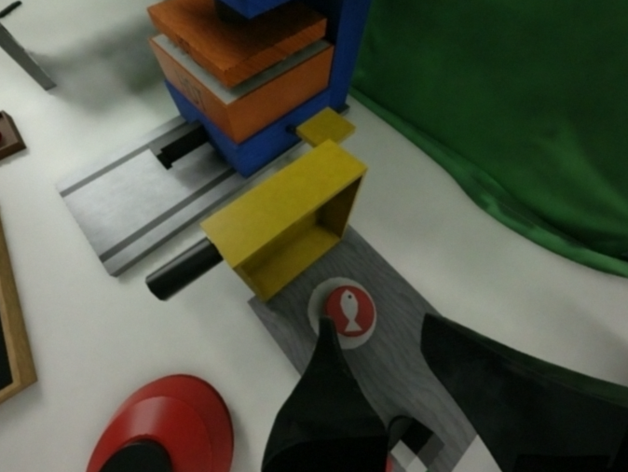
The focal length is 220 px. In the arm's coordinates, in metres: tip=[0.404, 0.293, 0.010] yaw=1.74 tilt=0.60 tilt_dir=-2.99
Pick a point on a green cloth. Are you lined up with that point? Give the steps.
Green cloth: at (503, 202)
Where the gripper would land if it went straight down: (350, 328)
Error right in the picture ≈ 0.219 m
Error up in the picture ≈ 0.140 m
Picture right, in the arm's axes = (cos(yaw), sin(yaw)) = (cos(1.74), sin(1.74)) = (-0.168, 0.986)
Picture up, in the arm's axes = (-sin(yaw), cos(yaw)) = (-0.986, -0.168)
Move = error right × picture right + error up × picture up = 0.219 × (-0.168, 0.986) + 0.140 × (-0.986, -0.168) = (-0.175, 0.192) m
Goal = tip + move = (0.404, 0.293) + (-0.175, 0.192) = (0.229, 0.485) m
Length of the move = √((-0.175)² + 0.192²) = 0.260 m
Lined up (within 0.02 m)? 0.260 ≥ 0.02, so no
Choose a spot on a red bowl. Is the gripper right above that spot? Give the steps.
Red bowl: at (149, 444)
Where the gripper would land if it went straight down: (350, 328)
Error right in the picture ≈ -0.134 m
Error up in the picture ≈ -0.068 m
Picture right, in the arm's axes = (cos(yaw), sin(yaw)) = (cos(1.74), sin(1.74)) = (-0.168, 0.986)
Picture up, in the arm's axes = (-sin(yaw), cos(yaw)) = (-0.986, -0.168)
Move = error right × picture right + error up × picture up = -0.134 × (-0.168, 0.986) + (-0.068) × (-0.986, -0.168) = (0.090, -0.121) m
Goal = tip + move = (0.404, 0.293) + (0.090, -0.121) = (0.494, 0.172) m
Length of the move = √(0.090² + (-0.121)²) = 0.151 m
Lined up (within 0.02 m)? 0.151 ≥ 0.02, so no
